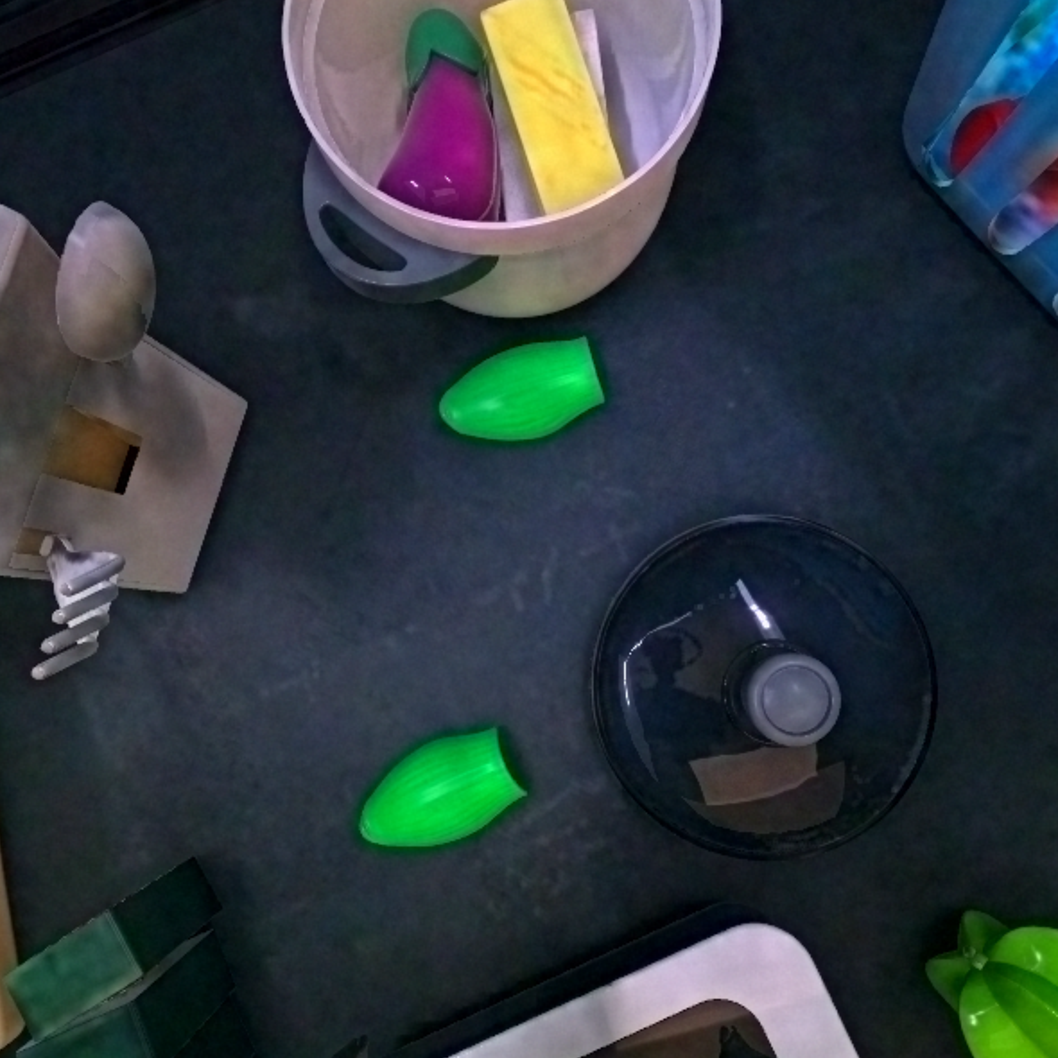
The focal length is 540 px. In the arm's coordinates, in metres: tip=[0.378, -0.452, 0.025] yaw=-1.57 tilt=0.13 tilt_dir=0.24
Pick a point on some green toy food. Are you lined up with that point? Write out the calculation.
Green toy food: at (1010, 1023)
Spot straight below the gripper: (551, 847)
Offset right in the image ≈ 0.128 m
Offset up in the image ≈ -0.032 m
Image right, in the arm's axes = (cos(yaw), sin(yaw)) = (cos(-1.57), sin(-1.57)) = (0.001, -1.000)
Image up, in the arm's axes = (-sin(yaw), cos(yaw)) = (1.000, 0.001)
Move = offset right × image right + offset up × image up = 0.128 × (0.001, -1.000) + (-0.032) × (1.000, 0.001) = (-0.032, -0.128) m
New position = tip + move = (0.378, -0.452) + (-0.032, -0.128) = (0.346, -0.580) m
Distance to move = √((-0.032)² + (-0.128)²) = 0.132 m
Lined up (within 0.02 m)? 0.132 ≥ 0.02, so no
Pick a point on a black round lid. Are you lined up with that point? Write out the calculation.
Black round lid: at (746, 687)
Spot straight below the gripper: (551, 847)
Offset right in the image ≈ 0.059 m
Offset up in the image ≈ 0.060 m
Image right, in the arm's axes = (cos(yaw), sin(yaw)) = (cos(-1.57), sin(-1.57)) = (0.001, -1.000)
Image up, in the arm's axes = (-sin(yaw), cos(yaw)) = (1.000, 0.001)
Move = offset right × image right + offset up × image up = 0.059 × (0.001, -1.000) + 0.060 × (1.000, 0.001) = (0.060, -0.059) m
New position = tip + move = (0.378, -0.452) + (0.060, -0.059) = (0.438, -0.511) m
Distance to move = √(0.060² + (-0.059)²) = 0.084 m
Lined up (within 0.02 m)? 0.084 ≥ 0.02, so no
